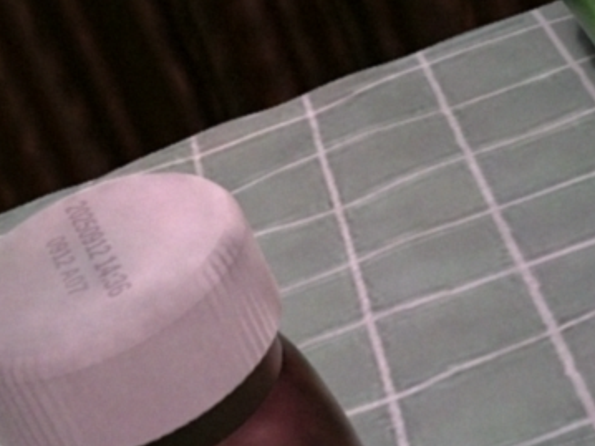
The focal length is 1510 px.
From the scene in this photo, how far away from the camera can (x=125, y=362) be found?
172 millimetres

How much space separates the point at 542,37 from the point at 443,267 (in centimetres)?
14.5

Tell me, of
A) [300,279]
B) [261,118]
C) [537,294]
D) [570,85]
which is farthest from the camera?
[261,118]

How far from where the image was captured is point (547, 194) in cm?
48.0

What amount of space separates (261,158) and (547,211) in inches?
5.35

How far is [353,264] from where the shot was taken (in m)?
0.49

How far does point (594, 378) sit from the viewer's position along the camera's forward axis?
0.39 m

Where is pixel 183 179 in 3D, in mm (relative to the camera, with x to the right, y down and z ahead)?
(-15, -6, 194)

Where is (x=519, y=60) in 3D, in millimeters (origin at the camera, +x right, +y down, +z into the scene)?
(81, -59, 564)

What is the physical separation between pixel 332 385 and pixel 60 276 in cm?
25.5

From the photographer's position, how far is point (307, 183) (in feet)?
1.77

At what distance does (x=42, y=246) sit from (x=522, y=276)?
27.1 cm

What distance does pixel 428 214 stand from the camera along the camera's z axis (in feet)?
1.62

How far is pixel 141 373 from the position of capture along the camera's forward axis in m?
0.17

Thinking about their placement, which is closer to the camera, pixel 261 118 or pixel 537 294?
pixel 537 294

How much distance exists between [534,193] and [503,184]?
0.01 meters

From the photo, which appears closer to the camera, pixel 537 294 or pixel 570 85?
pixel 537 294

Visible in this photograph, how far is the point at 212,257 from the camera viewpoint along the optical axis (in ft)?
0.58

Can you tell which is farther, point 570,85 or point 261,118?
point 261,118

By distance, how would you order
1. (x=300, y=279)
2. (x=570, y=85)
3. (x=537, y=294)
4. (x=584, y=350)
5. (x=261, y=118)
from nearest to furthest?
(x=584, y=350) → (x=537, y=294) → (x=300, y=279) → (x=570, y=85) → (x=261, y=118)

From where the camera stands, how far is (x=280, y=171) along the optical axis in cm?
55.3

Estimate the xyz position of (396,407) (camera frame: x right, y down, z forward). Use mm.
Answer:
(27, 50, 415)

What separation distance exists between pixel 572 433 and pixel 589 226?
0.306 feet
